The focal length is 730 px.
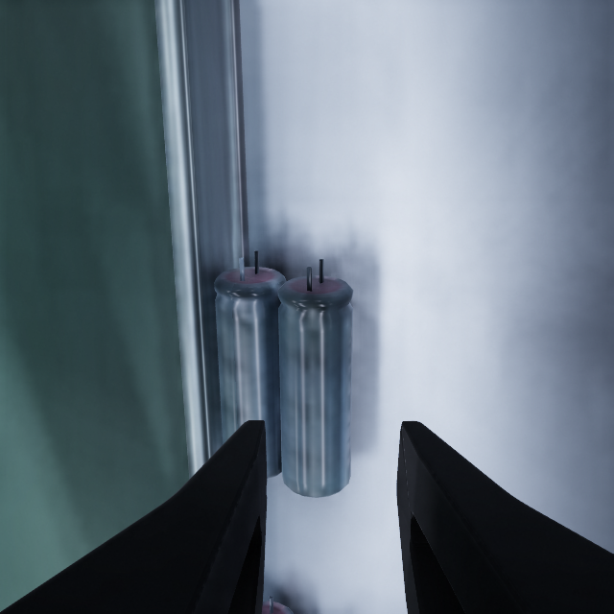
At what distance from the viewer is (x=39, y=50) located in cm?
15.4

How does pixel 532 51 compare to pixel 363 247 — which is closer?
pixel 532 51

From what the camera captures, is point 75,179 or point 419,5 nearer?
point 419,5

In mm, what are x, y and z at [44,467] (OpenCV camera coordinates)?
(-70, 43, 196)

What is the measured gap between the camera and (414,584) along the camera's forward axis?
0.324 ft

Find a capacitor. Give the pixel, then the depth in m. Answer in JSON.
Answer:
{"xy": [302, 339], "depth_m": 0.128}

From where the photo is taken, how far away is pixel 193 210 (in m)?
0.127

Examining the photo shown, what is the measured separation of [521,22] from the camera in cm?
11.2

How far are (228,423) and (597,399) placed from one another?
67 millimetres

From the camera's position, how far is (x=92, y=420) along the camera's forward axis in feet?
0.597

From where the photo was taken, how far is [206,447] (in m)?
0.143

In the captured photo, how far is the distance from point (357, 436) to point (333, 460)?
0.042 ft

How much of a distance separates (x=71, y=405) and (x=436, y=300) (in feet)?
0.329

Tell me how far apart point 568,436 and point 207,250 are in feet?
0.237

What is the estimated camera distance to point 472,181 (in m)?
0.123

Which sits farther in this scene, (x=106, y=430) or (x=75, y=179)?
(x=106, y=430)

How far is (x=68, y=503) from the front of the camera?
0.643 feet

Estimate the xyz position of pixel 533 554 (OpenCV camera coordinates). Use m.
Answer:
(0.020, 0.022, 0.065)
